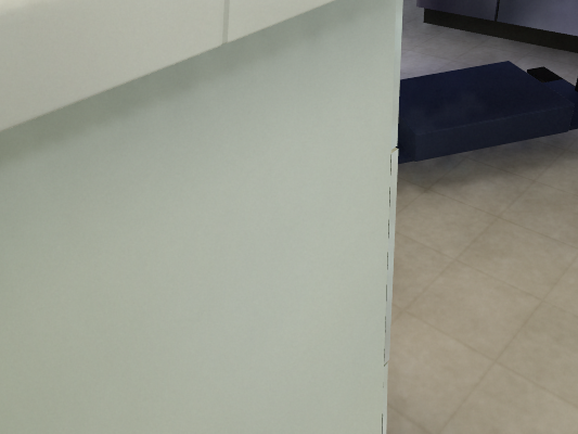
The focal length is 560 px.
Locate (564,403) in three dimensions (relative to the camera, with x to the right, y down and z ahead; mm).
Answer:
(535, 361, 1070)

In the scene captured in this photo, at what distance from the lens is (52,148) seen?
0.273 metres

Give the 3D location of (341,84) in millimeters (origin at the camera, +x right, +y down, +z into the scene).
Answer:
(39, -100, 417)

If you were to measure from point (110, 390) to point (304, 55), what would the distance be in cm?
25.5

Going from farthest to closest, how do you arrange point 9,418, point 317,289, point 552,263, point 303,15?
point 552,263 → point 317,289 → point 303,15 → point 9,418

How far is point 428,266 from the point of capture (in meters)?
1.408

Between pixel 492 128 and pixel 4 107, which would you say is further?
pixel 492 128

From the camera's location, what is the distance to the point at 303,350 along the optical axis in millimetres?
530

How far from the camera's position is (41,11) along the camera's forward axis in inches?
9.03

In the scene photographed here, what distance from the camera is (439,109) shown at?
1612 mm

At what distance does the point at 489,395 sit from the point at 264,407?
2.426 feet

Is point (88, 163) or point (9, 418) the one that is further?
point (9, 418)

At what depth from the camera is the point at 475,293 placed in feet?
4.330

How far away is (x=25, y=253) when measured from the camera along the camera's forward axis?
0.932 ft

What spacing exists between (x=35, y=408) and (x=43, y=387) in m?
0.013

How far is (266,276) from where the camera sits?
441 millimetres

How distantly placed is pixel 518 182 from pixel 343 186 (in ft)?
4.467
